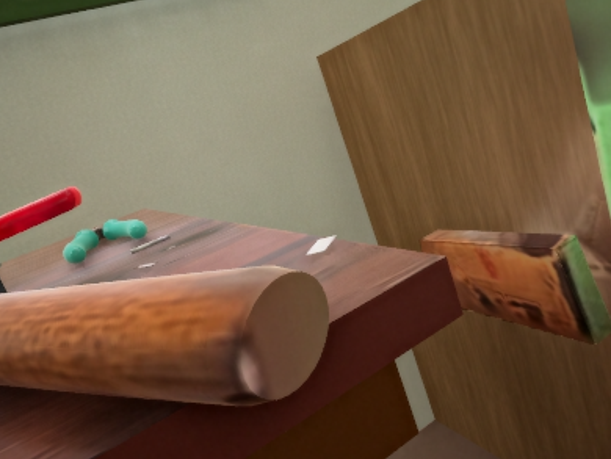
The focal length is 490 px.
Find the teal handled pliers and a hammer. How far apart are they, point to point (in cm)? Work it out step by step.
Teal handled pliers: at (101, 232), depth ≈ 46.6 cm
Hammer: at (187, 340), depth ≈ 9.4 cm
Offset in the image plane ≈ 19.3 cm
Depth offset = 46.6 − 9.4 = 37.2 cm
Total distance = √(offset in the image plane² + depth offset²) = √(19.3² + 37.2²) = 41.9 cm
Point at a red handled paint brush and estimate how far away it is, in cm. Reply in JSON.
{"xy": [52, 207], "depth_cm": 26.3}
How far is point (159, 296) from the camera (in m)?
0.108
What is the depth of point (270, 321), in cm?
9.7
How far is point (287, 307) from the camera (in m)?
0.102
